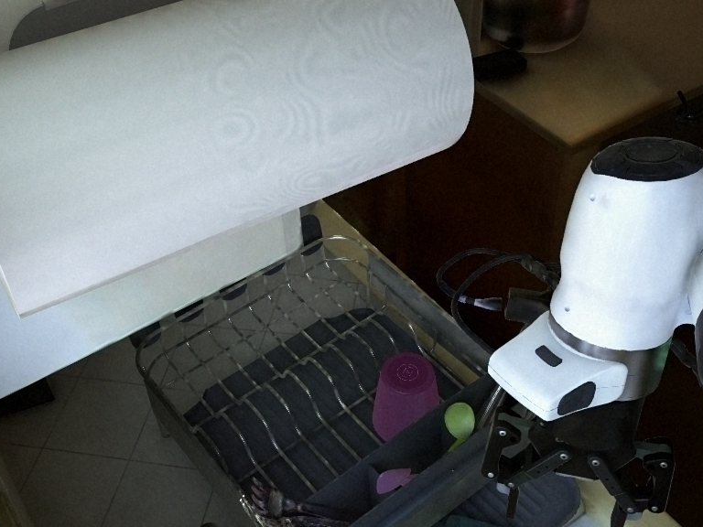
The distance from the camera to point (449,93) is 51.3 centimeters.
The segment joining the paper towel roll seen at (156,176) and the black rectangular block seen at (508,57) has a length of 122.2 centimeters.
The dish drying rack seen at (466,354) and the metal utensils seen at (274,510) are 33.8 centimeters apart.
Subtracting the depth of the metal utensils seen at (274,510) from that of the black rectangular block seen at (508,57) gives 77.6 centimeters.
Behind the paper towel roll seen at (156,176), at a greater camera distance, sits point (530,155), by 118.6 centimeters.
Between point (223,489) and point (142,397), the one more in the foreground is point (223,489).
The camera is separated from the dish drying rack seen at (466,354) by 102.9 centimeters.
